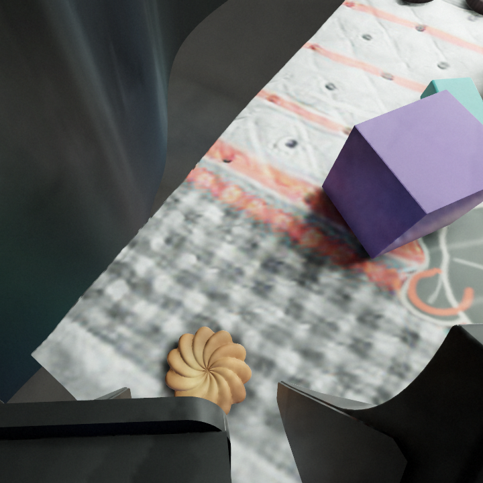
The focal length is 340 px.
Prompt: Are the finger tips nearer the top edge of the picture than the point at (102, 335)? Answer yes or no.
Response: no

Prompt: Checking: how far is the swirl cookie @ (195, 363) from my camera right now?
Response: about 189 millimetres

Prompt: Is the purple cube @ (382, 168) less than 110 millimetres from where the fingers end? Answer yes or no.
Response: no

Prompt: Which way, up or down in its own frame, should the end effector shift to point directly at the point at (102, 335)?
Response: down

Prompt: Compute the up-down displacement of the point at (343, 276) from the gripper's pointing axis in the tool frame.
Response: up: 15 millimetres

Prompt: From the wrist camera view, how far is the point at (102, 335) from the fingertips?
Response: about 80 millimetres

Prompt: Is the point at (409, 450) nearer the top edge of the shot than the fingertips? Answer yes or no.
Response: no

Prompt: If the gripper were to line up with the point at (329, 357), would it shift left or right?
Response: right

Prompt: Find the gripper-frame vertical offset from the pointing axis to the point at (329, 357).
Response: down: 17 millimetres

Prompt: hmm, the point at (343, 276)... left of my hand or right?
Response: right

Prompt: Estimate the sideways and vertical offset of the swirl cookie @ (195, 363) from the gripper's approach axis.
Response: left: 3 millimetres, down: 17 millimetres

